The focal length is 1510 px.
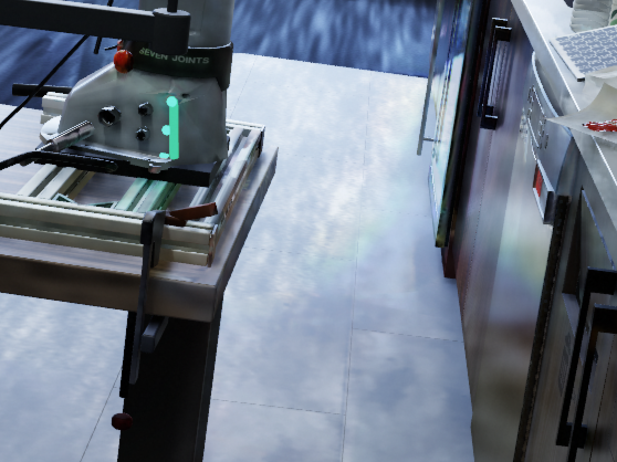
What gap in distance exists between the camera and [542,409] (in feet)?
6.884

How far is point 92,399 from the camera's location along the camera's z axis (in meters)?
2.999

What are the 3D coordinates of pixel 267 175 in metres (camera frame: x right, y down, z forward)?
(-0.055, -0.075, 2.027)

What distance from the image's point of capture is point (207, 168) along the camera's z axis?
1.795 meters

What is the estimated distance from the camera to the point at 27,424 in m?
2.870

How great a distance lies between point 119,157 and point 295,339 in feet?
5.408

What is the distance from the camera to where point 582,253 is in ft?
6.613

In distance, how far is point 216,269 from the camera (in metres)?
1.638

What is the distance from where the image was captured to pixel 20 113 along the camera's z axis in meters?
2.138

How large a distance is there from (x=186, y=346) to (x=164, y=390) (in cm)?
6.5

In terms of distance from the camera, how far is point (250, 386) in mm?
3134

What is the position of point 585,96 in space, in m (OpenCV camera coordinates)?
(0.389, -0.189, 2.097)

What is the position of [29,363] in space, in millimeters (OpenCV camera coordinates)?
(-558, 264, 3126)

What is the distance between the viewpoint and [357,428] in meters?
3.002
